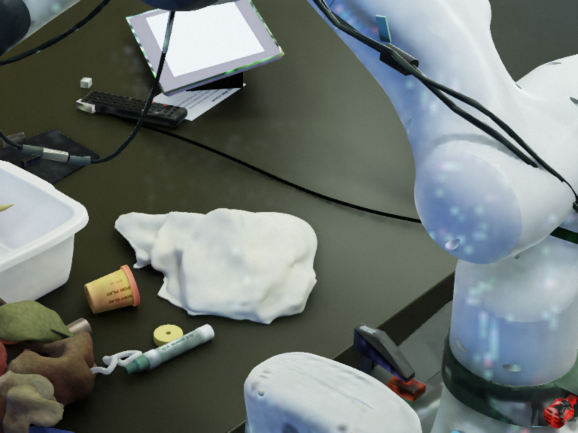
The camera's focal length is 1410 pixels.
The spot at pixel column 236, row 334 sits 1.72 metres from the camera.
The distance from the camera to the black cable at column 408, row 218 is 1.93 metres.
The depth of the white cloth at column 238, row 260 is 1.76 metres.
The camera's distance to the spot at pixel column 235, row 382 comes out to 1.64 metres.
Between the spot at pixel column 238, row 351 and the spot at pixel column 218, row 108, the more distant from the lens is the spot at pixel column 218, row 108.
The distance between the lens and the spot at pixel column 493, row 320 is 1.16 metres.
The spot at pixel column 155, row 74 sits 2.23 metres from the camera.
